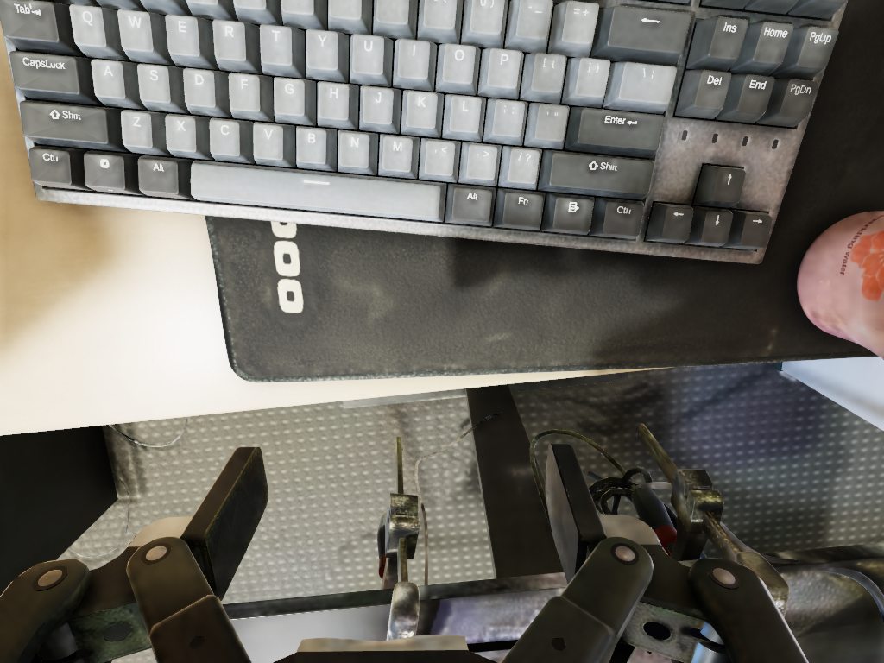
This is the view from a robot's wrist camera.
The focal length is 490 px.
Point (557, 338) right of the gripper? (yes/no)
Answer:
Yes
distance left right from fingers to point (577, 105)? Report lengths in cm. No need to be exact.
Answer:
From here, 7 centimetres to the right.
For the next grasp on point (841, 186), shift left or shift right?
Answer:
For point (841, 186), it's right.
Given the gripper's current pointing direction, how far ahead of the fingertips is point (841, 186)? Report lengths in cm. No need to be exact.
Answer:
13 centimetres in the pointing direction.
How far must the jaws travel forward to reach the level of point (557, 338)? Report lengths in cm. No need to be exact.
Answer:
It's 12 centimetres.
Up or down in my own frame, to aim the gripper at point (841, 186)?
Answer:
It's up.
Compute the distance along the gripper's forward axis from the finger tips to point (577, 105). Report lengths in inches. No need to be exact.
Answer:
5 inches along the approach axis.
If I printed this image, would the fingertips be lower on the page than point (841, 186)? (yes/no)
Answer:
Yes.
